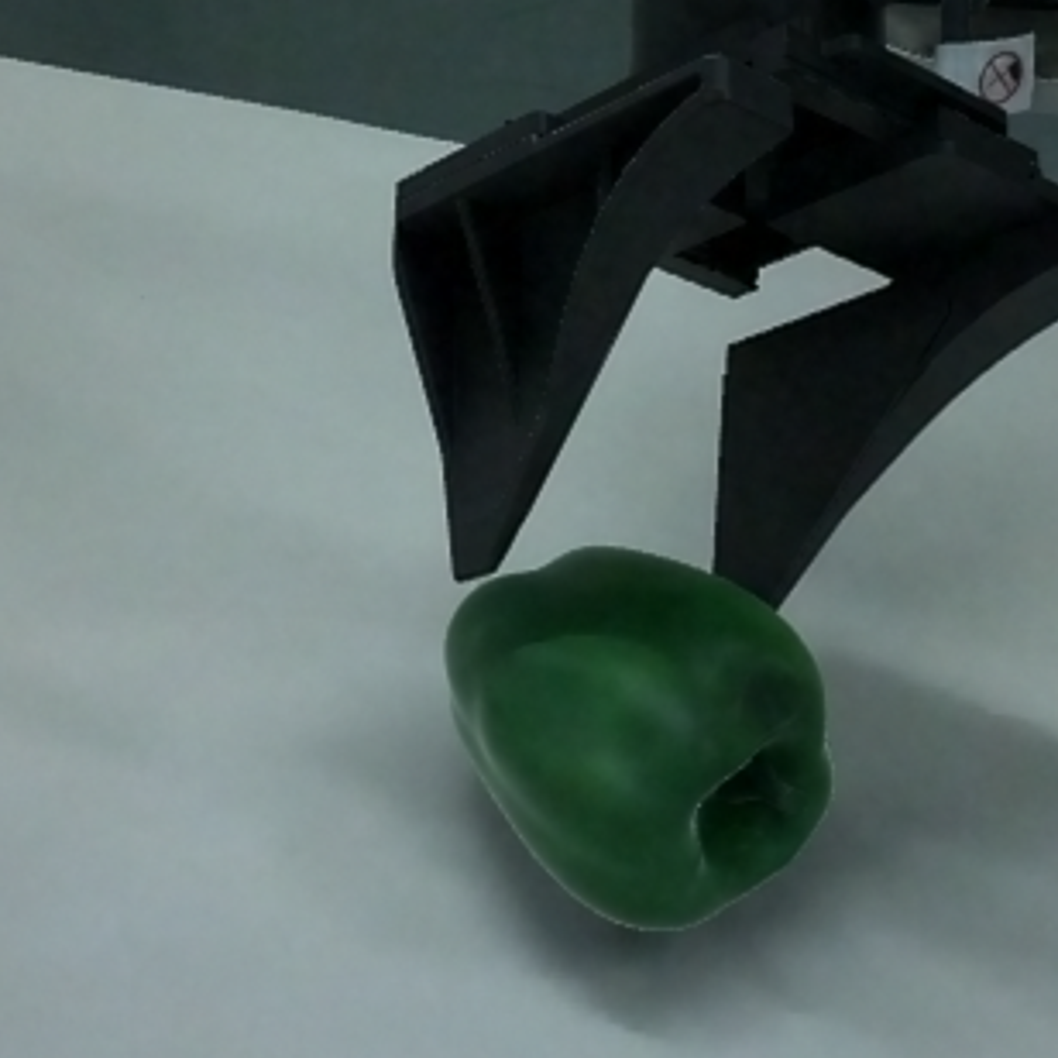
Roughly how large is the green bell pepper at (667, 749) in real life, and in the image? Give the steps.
Physical size ≈ 8.4 cm
Edges: (546, 566), (759, 886)
Size in pixels = √((759 − 546)² + (886 − 566)²) = 384 px
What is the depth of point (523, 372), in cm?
48.0
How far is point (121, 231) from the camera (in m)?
0.819
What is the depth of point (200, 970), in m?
0.475
